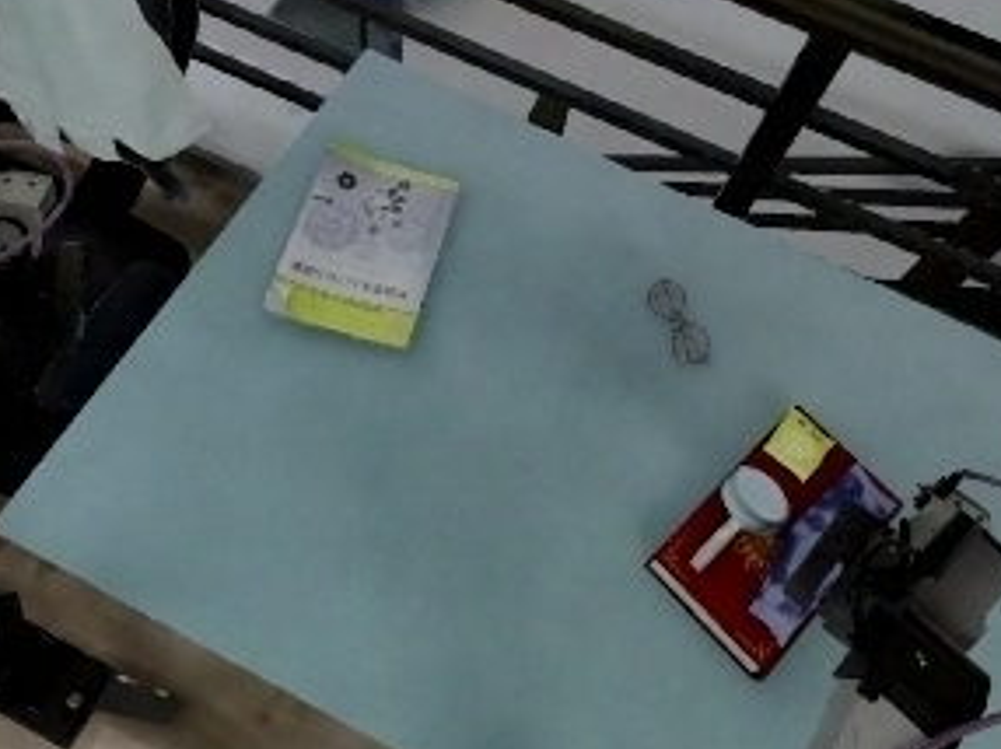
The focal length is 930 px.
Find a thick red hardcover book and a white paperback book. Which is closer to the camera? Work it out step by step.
Thick red hardcover book: pixel (726, 589), depth ≈ 103.5 cm
White paperback book: pixel (386, 246), depth ≈ 122.5 cm
Depths: 103.5 < 122.5
Answer: thick red hardcover book
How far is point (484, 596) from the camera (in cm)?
104.4
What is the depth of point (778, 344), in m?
1.256
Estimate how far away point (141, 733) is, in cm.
157.7
